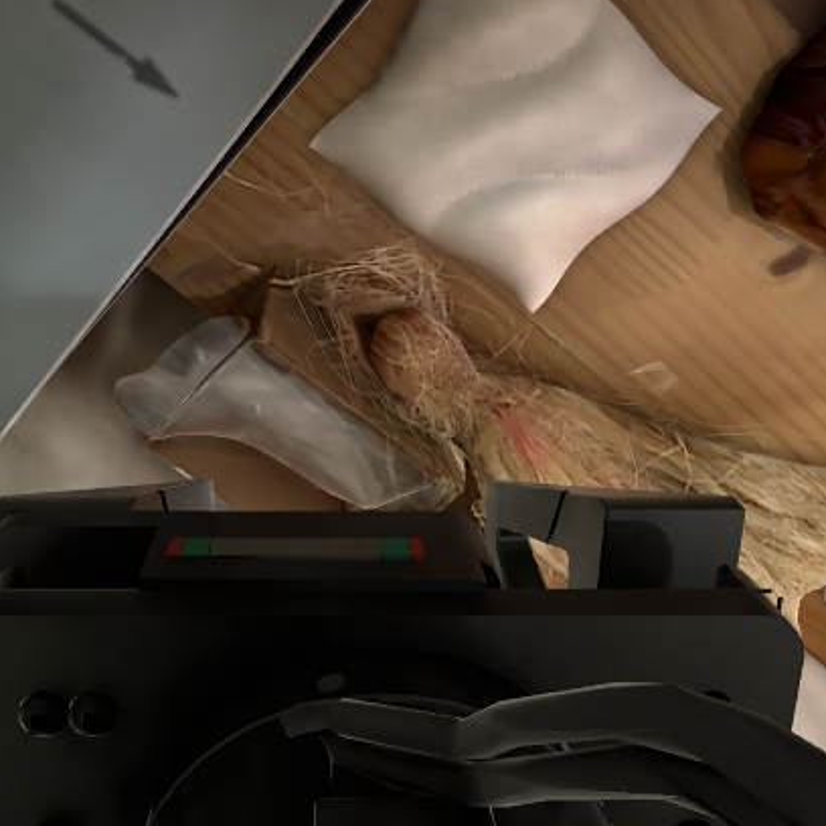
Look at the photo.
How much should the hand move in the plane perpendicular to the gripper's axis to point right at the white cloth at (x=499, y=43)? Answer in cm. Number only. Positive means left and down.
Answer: [-7.1, -11.1]
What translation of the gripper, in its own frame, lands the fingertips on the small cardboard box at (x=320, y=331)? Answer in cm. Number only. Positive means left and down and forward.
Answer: [0.7, 2.5, 26.7]
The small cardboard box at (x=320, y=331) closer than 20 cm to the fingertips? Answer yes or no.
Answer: no
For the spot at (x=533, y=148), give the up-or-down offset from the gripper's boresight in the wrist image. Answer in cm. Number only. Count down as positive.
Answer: -6.5
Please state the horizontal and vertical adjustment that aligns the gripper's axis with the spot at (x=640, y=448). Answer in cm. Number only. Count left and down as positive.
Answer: [-16.1, 8.8]
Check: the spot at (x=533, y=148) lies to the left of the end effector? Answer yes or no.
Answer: no
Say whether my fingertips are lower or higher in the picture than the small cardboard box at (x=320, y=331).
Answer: lower
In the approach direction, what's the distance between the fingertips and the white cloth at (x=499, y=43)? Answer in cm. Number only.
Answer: 24.5
